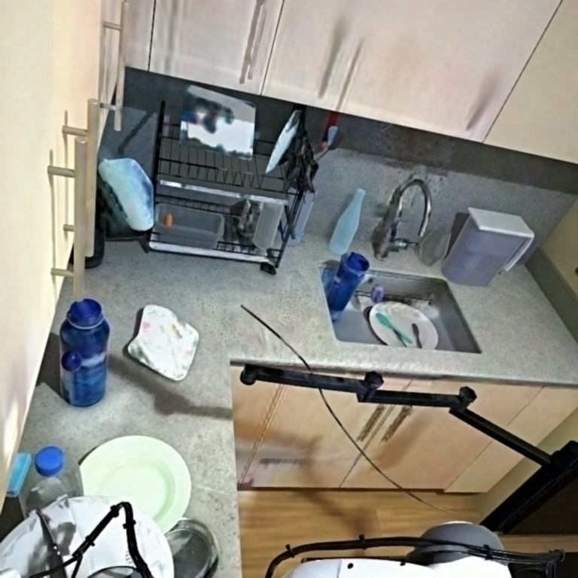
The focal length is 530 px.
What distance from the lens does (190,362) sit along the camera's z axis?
4.533 ft

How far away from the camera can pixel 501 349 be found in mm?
1776

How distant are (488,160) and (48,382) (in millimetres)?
1545

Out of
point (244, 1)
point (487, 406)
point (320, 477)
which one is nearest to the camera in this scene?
point (244, 1)

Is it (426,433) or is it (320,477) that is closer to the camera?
(426,433)

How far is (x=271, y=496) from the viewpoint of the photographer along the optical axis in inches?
84.90

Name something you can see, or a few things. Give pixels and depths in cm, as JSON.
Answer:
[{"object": "white floral square", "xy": [164, 353], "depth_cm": 135.5}, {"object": "bottle", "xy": [342, 244], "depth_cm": 188.4}, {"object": "clear container", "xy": [202, 229], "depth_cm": 173.3}, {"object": "black dish rack", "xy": [268, 186], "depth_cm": 160.0}, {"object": "jug", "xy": [479, 246], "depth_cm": 186.7}, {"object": "chopping board", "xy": [217, 123], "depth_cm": 154.7}]

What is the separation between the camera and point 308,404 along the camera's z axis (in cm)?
168.4

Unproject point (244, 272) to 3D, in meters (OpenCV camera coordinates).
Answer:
(-0.142, -0.052, 1.709)

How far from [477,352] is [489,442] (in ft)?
1.519

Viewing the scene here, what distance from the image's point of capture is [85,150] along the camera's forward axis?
1.591 ft

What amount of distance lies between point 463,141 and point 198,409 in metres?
1.229

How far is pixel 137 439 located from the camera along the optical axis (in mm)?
1159

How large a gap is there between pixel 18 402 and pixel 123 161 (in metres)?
0.967

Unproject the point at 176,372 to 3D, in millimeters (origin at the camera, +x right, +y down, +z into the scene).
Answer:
(-283, 209, 1337)

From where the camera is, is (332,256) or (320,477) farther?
(320,477)

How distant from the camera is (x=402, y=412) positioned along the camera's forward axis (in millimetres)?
1784

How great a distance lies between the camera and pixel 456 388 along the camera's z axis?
1.727 meters
